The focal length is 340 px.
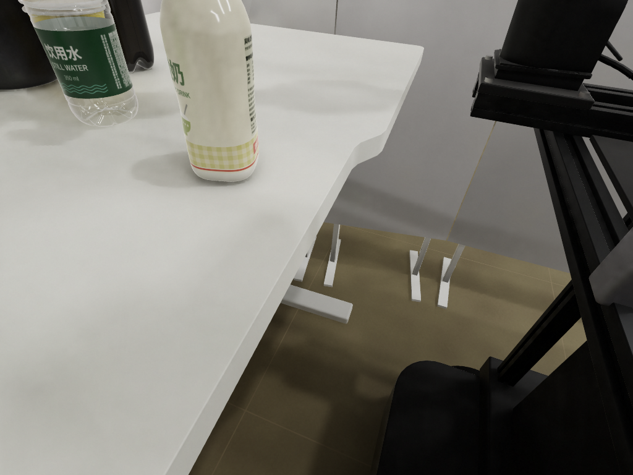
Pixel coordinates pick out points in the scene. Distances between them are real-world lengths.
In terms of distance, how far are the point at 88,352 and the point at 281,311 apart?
36.89 inches

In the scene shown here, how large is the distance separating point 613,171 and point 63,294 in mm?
435

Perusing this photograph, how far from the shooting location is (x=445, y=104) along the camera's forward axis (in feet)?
2.63

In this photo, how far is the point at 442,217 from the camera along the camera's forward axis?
1011mm

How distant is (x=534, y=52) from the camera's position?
1.177 ft

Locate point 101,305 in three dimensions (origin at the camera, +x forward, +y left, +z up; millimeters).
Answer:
(176, 113, -36)

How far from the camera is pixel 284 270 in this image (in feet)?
0.66

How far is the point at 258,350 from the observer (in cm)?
97.3

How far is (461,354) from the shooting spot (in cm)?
99.5

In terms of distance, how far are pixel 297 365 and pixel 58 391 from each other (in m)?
0.85

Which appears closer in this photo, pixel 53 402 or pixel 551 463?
pixel 53 402

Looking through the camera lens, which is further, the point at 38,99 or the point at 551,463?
the point at 551,463

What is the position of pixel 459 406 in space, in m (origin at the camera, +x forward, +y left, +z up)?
(0.691, -0.293, -0.346)

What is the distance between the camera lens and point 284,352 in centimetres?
97.1

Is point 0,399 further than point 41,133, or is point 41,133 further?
point 41,133

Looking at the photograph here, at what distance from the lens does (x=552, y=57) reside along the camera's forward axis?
357 millimetres

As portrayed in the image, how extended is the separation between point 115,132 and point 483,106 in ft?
1.31
